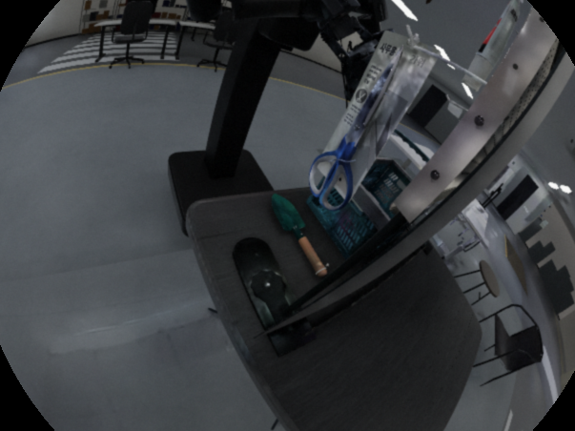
The pegboard display located at (445, 173) or point (284, 193): which one is nearer the camera?
Answer:
The pegboard display located at (445, 173)
Is point (334, 155) farther from the camera than point (265, 245)? (Y/N)
Answer:
N
Between the pegboard display located at (445, 173) and point (348, 419), what's the distance?
Answer:
15.5 in
Estimate depth: point (348, 419).
Answer:
9.7 in
Give me the direct distance from point (334, 155) to point (174, 161).
Answer:
46.6 in
Taking 30 in as the threshold, is point (259, 2) beyond it from the camera? (Y/N)
Answer:
N
Say the depth of point (174, 161).
Answer:
45.1 in
